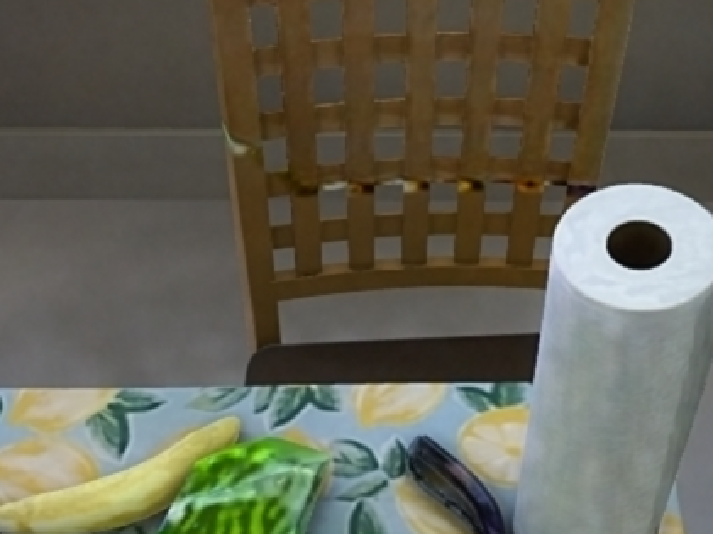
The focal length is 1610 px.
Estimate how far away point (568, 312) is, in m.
0.907
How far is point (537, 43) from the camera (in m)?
1.429
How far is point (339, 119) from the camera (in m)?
1.468
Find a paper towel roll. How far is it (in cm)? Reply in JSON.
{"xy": [620, 272], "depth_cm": 89.6}
